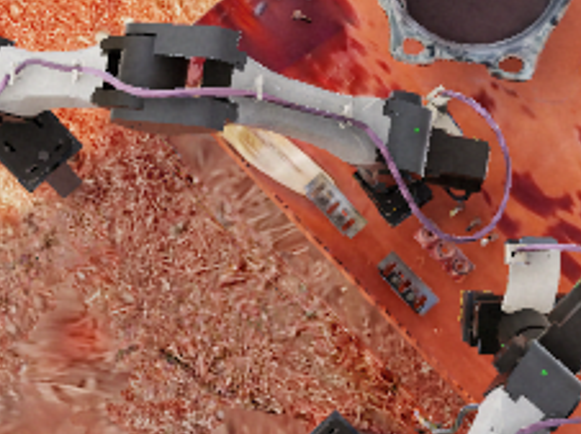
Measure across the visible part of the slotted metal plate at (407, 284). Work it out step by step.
Physical size ≈ 7.7 cm
Edges: (384, 259), (429, 307)
Size in the image = sqrt((429 - 384)^2 + (307 - 259)^2) = 66 px
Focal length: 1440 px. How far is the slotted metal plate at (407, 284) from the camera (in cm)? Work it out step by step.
Depth = focal length * physical size / size in the image = 1440 * 7.7 / 66 = 168.0 cm
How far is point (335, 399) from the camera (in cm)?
244.7
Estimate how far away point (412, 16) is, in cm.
163.9
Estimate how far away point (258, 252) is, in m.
2.430
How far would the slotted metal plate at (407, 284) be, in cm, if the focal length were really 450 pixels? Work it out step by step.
Depth = focal length * physical size / size in the image = 450 * 7.7 / 66 = 52.5 cm
